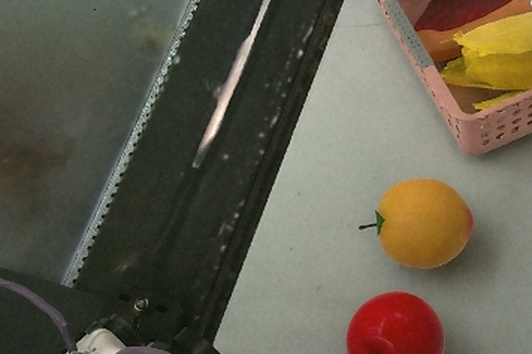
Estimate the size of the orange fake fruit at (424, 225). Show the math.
Real size: about 7.8 cm
Edges: (386, 191), (457, 255)
Size in pixels = sqrt((457 - 386)^2 + (255 - 191)^2) = 96 px
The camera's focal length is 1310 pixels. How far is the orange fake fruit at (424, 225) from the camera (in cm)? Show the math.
Distance from the camera = focal length * real size / size in pixels = 1310 * 7.8 / 96 = 106.4 cm
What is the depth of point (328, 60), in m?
1.244
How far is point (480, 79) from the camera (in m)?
1.170
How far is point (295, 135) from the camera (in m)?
1.206
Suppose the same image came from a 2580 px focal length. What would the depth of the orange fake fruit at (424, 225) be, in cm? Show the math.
Distance from the camera = focal length * real size / size in pixels = 2580 * 7.8 / 96 = 209.6 cm
